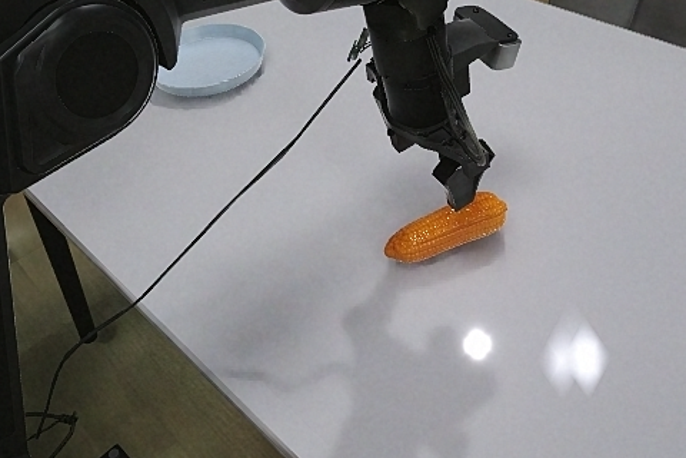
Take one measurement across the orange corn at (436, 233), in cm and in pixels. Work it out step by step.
Physical size ~ 13.1 cm
Endpoints: (386, 256), (505, 203)
Size in pixels = sqrt((505 - 386)**2 + (256 - 203)**2) = 130 px
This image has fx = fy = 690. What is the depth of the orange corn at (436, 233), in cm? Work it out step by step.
Distance from the camera = focal length * physical size / size in pixels = 690 * 13.1 / 130 = 69.5 cm
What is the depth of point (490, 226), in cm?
68.8
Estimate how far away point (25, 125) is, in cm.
26.9
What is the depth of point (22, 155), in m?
0.27
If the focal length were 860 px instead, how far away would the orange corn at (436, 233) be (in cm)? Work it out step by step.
Distance from the camera = focal length * physical size / size in pixels = 860 * 13.1 / 130 = 86.7 cm
